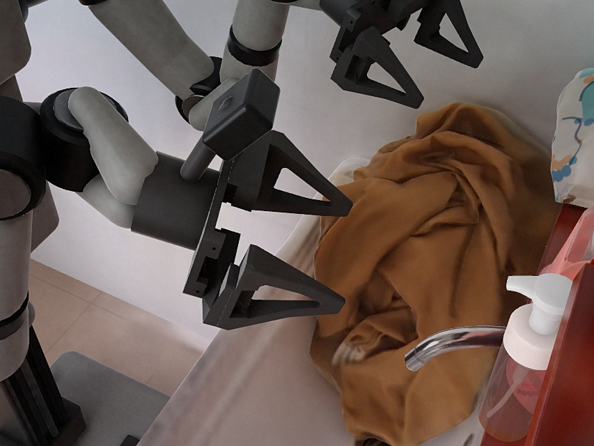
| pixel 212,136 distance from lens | 41.0 cm |
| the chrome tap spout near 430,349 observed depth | 74.3 cm |
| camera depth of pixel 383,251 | 96.3 cm |
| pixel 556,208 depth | 104.5 cm |
